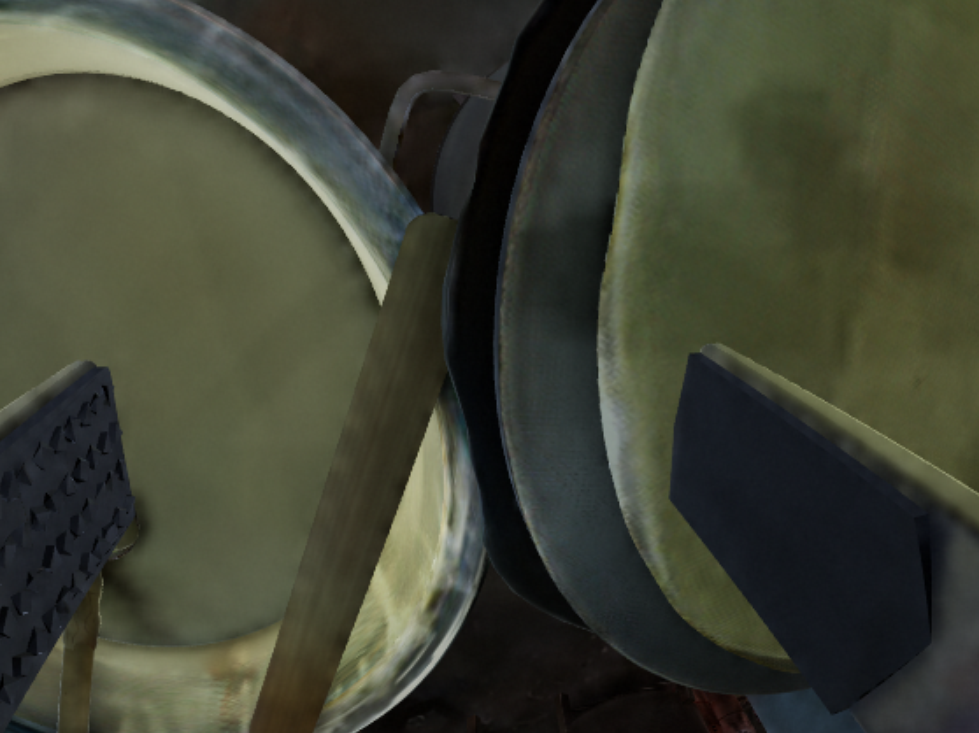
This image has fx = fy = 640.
The displacement from the fingertips to the wooden stick near (x=337, y=542) in the end-effector frame is 28 mm to the left, 154 mm down and 203 mm forward.
Considering the spot at (x=932, y=398) and the spot at (x=127, y=204), the one nearest the gripper tips turns out to be the spot at (x=932, y=398).
